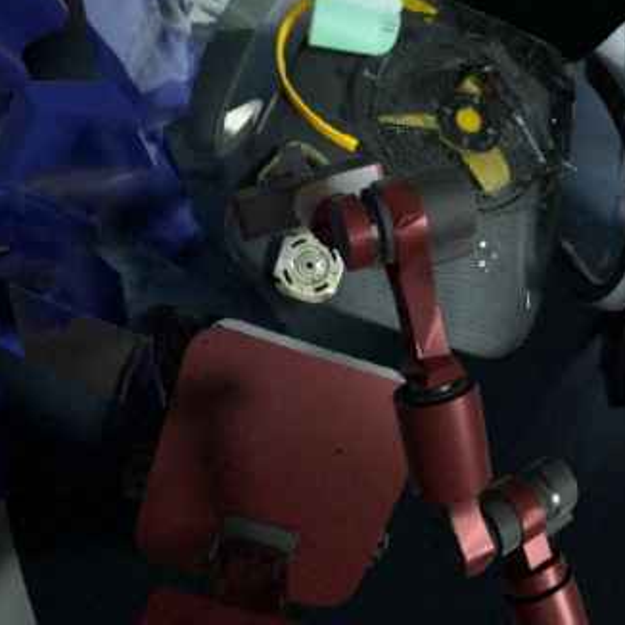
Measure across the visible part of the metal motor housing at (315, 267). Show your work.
True size ~ 8.8 cm
Edges: (278, 255), (341, 276)
Size in the image = sqrt((341 - 278)**2 + (276 - 255)**2) = 66 px
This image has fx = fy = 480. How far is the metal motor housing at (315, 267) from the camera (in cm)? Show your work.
Distance = focal length * true size / size in the image = 480 * 8.8 / 66 = 64.0 cm
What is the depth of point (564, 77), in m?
0.690
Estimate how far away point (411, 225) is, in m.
0.325
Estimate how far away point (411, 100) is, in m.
0.677
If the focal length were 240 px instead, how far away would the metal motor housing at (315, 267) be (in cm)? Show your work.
Distance = focal length * true size / size in the image = 240 * 8.8 / 66 = 32.0 cm
